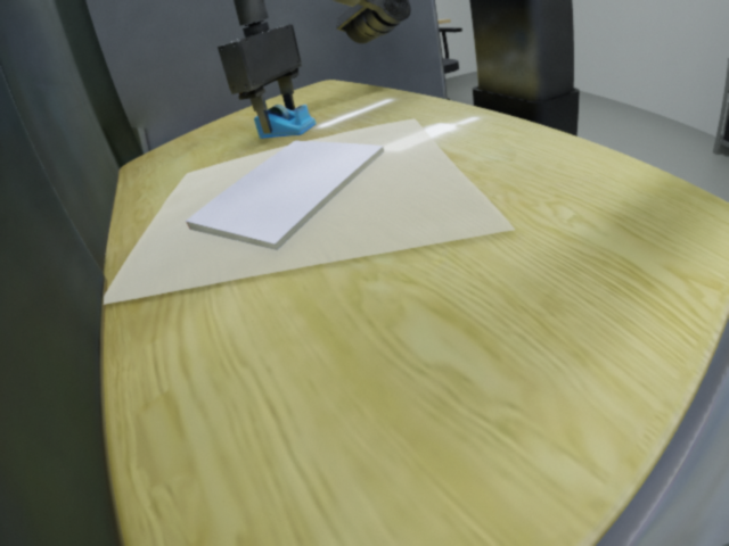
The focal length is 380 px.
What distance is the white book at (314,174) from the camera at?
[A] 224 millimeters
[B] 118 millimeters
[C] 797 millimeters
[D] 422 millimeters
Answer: D
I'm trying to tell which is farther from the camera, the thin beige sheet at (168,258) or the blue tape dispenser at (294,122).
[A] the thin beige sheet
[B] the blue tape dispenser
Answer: B
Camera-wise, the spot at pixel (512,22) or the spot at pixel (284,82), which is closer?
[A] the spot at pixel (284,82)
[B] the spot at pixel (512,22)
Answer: B
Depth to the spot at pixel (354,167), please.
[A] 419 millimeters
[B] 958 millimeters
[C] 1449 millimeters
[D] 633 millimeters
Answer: A
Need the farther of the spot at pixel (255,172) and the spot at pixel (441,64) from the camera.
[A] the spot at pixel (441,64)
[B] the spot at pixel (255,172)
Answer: A
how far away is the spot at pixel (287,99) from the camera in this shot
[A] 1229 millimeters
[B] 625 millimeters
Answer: B
